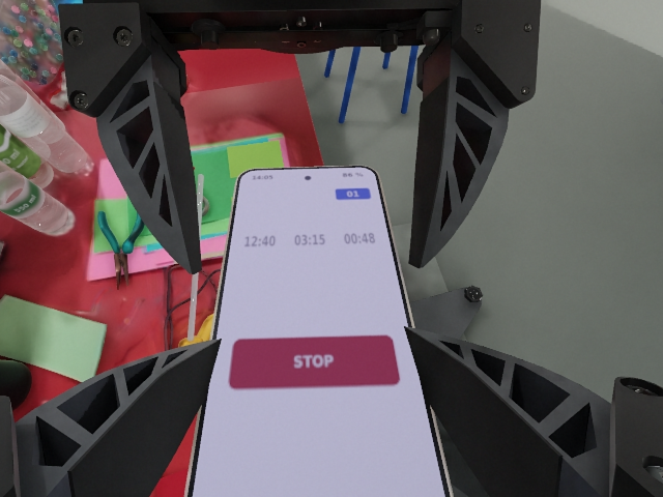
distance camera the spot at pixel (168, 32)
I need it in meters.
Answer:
about 0.108 m
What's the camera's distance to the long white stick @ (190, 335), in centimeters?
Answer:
about 39.9 cm
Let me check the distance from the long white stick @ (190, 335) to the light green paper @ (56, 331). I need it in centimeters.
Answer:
about 26.9 cm
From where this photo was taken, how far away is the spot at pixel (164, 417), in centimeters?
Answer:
about 7.9 cm
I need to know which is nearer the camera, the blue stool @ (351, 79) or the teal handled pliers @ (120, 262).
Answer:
the teal handled pliers
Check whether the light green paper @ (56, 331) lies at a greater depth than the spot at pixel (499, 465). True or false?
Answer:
true
